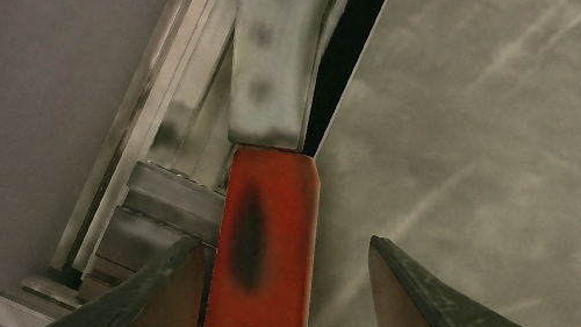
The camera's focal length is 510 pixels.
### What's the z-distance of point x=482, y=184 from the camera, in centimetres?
18.8 centimetres.

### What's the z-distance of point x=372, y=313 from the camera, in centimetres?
19.0 centimetres.

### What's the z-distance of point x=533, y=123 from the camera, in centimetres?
18.7 centimetres.

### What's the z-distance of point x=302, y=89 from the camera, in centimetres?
17.8 centimetres.

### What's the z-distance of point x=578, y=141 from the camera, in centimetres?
18.8 centimetres.

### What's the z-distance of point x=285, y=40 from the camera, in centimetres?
18.0 centimetres.

